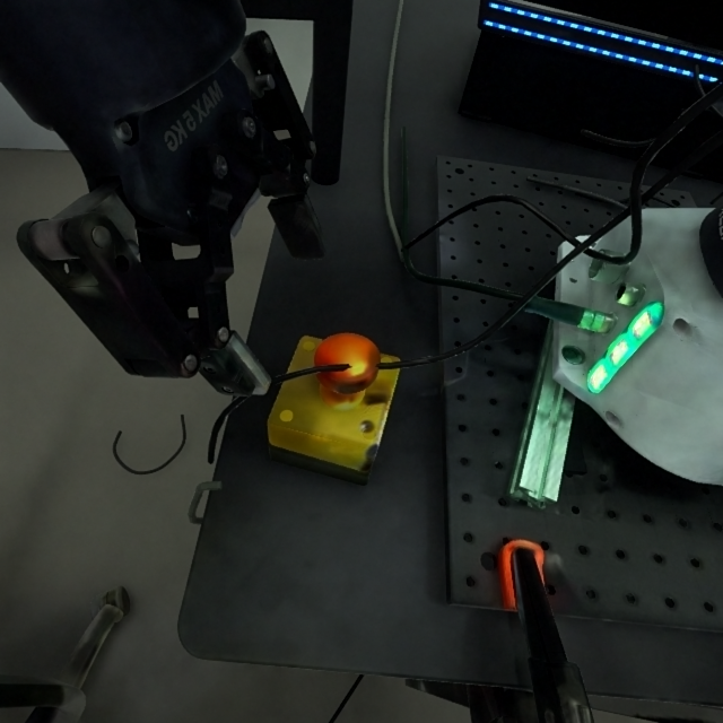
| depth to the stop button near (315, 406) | 27.9 cm |
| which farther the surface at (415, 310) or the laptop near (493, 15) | the laptop near (493, 15) |
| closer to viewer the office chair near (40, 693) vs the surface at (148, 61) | the surface at (148, 61) |
